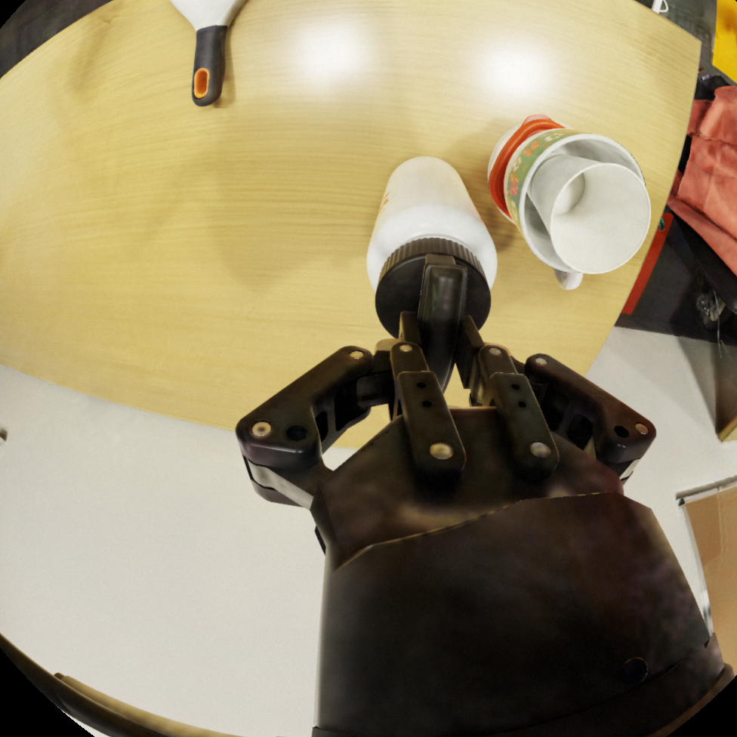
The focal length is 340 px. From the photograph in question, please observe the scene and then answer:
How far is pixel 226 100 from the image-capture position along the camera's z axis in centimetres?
29.0

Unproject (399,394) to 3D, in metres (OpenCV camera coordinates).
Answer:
(0.009, 0.008, 0.102)

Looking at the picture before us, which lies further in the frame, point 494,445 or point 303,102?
point 303,102

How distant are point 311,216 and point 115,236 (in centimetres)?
36.4

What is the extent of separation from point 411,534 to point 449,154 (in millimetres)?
390

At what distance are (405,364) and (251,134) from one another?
0.38 meters

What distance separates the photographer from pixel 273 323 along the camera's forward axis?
21.00 inches

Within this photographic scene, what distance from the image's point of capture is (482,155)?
0.32m

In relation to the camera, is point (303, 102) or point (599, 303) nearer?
point (303, 102)

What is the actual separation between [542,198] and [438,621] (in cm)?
26.9

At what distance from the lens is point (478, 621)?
3.1 cm

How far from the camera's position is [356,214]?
39.2 cm

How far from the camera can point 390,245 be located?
0.20 metres

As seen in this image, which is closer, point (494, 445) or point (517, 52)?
point (494, 445)

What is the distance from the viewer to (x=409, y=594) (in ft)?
0.12

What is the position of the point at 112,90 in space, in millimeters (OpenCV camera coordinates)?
(-371, -376, 257)

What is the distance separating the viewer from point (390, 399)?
0.13 m
